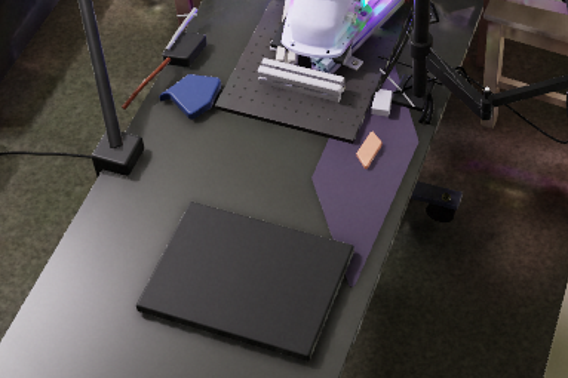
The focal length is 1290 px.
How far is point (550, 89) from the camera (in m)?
2.469
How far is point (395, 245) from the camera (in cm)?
333.7
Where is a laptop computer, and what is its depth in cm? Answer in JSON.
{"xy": [230, 254], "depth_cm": 242.9}
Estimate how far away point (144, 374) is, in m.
2.292
